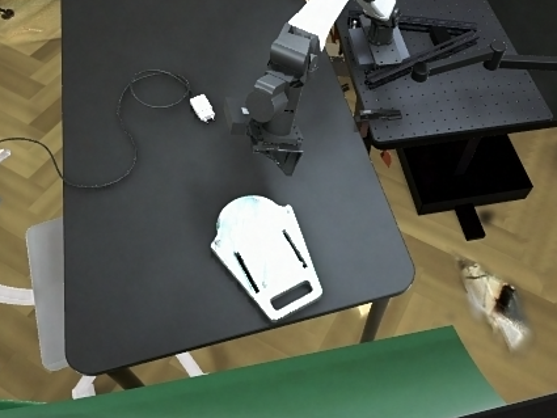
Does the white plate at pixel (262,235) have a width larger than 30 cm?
no

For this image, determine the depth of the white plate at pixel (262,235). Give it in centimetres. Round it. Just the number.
111

